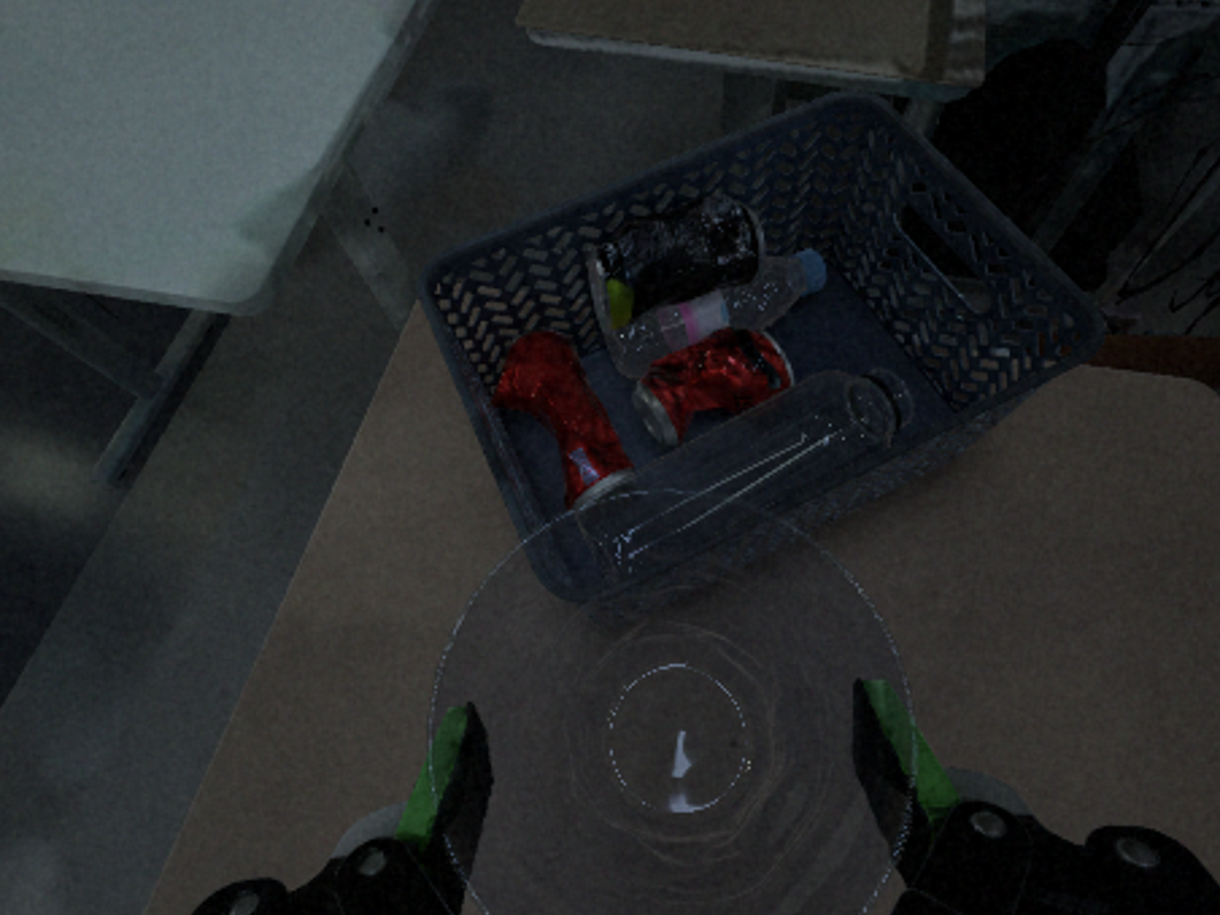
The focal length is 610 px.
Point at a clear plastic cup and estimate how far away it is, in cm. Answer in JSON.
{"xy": [703, 670], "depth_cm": 23.2}
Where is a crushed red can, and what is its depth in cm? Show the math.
Position in the image: (730, 384)
Opposite edges: (639, 416), (779, 346)
Span in pixels = sqrt((779 - 639)^2 + (416 - 346)^2) = 157 px
Physical span: about 10.5 cm
Distance from the camera = focal length * physical span / span in pixels = 610 * 10.5 / 157 = 40.8 cm
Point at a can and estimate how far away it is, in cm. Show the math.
Position in the image: (684, 241)
Opposite edges: (591, 286), (760, 226)
Span in pixels = sqrt((760 - 591)^2 + (286 - 226)^2) = 179 px
Physical span: about 11.3 cm
Distance from the camera = focal length * physical span / span in pixels = 610 * 11.3 / 179 = 38.5 cm
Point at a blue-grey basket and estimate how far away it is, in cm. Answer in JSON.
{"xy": [846, 314], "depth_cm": 46.7}
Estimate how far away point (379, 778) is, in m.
0.36
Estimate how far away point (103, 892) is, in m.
1.12
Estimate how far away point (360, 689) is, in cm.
38.2
